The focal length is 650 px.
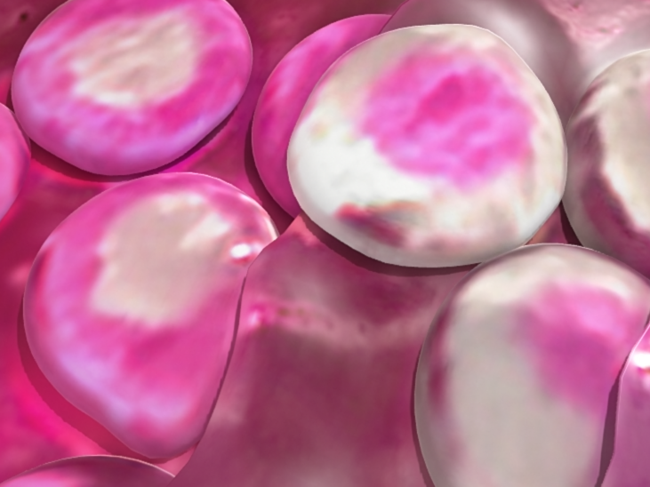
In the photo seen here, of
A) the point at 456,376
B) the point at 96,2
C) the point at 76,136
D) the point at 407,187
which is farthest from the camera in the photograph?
the point at 96,2

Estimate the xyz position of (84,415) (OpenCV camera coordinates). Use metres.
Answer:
(-0.065, 0.046, 0.176)

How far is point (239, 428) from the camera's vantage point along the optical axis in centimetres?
16.2

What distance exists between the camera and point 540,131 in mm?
195

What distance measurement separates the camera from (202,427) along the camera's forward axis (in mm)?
170

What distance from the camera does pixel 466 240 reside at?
181mm

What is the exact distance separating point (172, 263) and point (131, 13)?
0.102 metres

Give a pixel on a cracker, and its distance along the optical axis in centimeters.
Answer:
(477, 123), 19.4 centimeters

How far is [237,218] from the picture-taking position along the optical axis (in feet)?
0.633

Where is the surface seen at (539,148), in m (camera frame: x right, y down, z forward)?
(0.064, -0.028, 0.193)

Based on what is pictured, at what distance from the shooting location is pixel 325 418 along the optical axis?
0.548ft

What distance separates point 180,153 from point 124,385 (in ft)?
0.258

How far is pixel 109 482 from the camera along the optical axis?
0.159 metres

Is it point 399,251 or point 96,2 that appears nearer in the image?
point 399,251

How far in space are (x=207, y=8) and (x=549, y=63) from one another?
0.120 m

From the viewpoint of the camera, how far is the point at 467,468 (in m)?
0.155

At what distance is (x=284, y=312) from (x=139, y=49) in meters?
0.112

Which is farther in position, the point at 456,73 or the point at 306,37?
the point at 306,37
